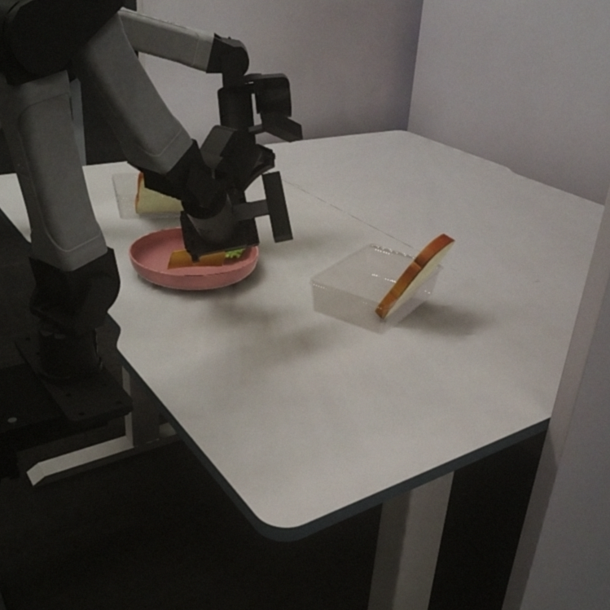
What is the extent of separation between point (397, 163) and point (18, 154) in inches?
50.67

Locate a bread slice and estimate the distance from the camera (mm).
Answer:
[426, 258], 1017 mm

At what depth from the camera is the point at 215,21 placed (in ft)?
5.664

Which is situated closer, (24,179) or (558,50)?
(24,179)

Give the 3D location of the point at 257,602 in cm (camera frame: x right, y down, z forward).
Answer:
(-9.8, 61.9, 153.8)

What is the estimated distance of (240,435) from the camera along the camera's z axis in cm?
82.1

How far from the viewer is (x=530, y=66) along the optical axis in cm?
178.9

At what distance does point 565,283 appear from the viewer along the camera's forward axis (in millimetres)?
1255

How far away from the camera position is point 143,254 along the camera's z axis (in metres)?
1.227

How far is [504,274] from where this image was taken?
1273 mm

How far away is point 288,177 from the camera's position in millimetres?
1699

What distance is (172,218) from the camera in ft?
4.639

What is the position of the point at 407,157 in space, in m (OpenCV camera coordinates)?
(0.267, -0.384, 1.918)

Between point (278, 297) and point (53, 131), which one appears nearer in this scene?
point (53, 131)

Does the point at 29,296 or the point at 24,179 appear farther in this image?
the point at 29,296

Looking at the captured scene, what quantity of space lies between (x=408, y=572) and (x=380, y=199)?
0.834 metres

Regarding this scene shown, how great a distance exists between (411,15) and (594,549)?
152.5cm

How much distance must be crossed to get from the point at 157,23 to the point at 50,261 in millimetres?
559
